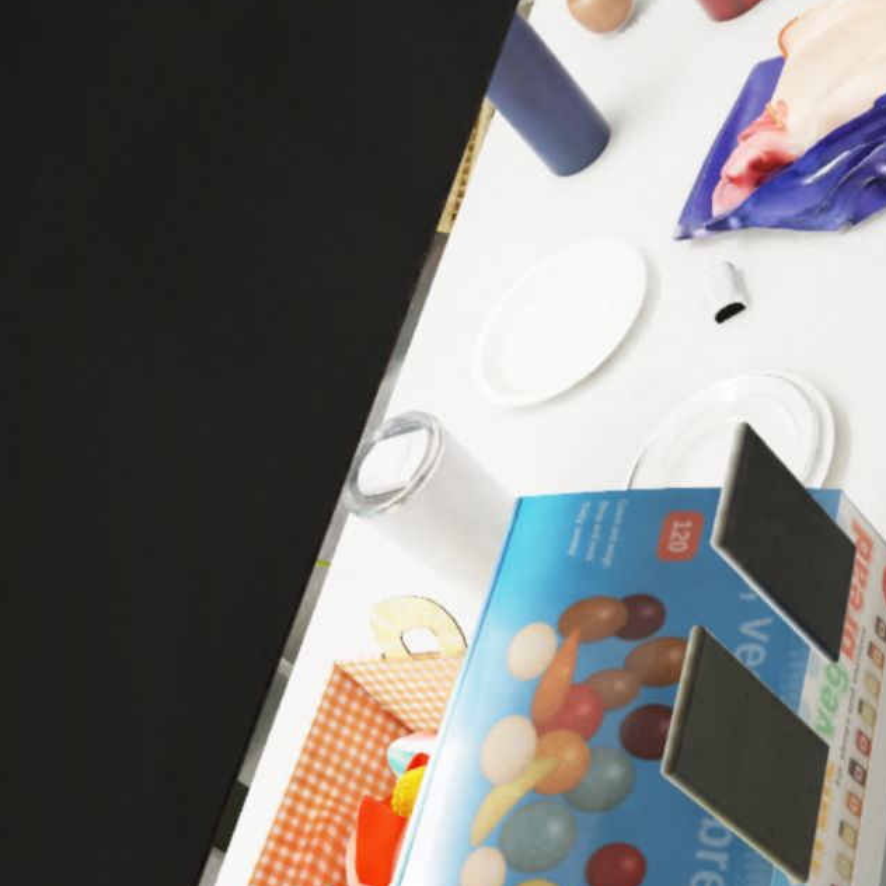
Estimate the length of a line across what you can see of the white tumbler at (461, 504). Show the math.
Actual span ~ 8.1 cm
Opposite edges: (413, 557), (491, 473)
Span in the image = sqrt((491 - 413)**2 + (557 - 473)**2) = 115 px
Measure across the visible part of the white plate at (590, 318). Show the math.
Actual span ~ 18.0 cm
Opposite edges: (483, 397), (634, 246)
Span in the image = sqrt((634 - 483)**2 + (397 - 246)**2) = 214 px
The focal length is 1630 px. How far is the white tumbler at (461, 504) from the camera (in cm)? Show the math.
Depth = focal length * actual span / span in the image = 1630 * 8.1 / 115 = 114.8 cm
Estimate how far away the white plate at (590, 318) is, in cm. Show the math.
Depth = focal length * actual span / span in the image = 1630 * 18.0 / 214 = 137.1 cm
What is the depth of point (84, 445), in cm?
45.8
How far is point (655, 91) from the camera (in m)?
1.530
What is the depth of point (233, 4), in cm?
53.0
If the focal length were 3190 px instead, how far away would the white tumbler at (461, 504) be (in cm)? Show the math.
Depth = focal length * actual span / span in the image = 3190 * 8.1 / 115 = 224.7 cm
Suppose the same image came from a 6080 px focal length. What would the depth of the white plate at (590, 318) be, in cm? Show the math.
Depth = focal length * actual span / span in the image = 6080 * 18.0 / 214 = 511.4 cm
